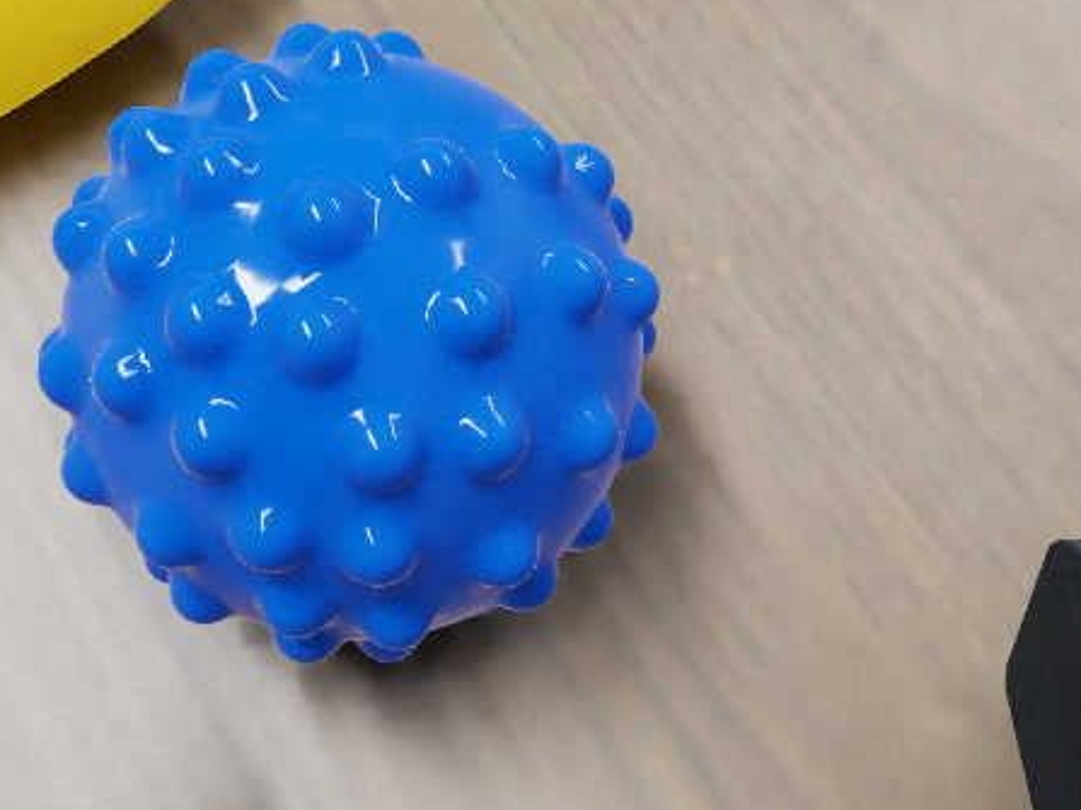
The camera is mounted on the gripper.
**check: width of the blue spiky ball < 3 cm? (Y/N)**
N

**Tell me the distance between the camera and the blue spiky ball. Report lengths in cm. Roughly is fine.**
10 cm

